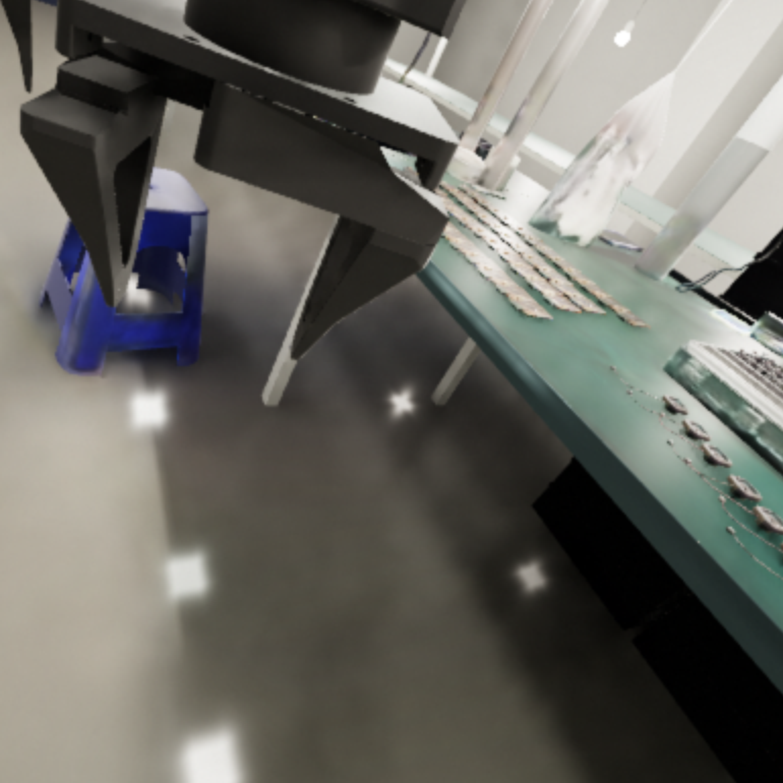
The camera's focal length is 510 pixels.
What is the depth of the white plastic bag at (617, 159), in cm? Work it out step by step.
Real size: about 12.0 cm
Opposite edges: (590, 140), (638, 175)
Size in pixels = sqrt((638 - 590)^2 + (175 - 140)^2) = 59 px
Distance = focal length * real size / size in pixels = 510 * 12.0 / 59 = 103.7 cm
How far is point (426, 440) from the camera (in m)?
1.602
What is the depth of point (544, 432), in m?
1.893
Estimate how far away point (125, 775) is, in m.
0.734
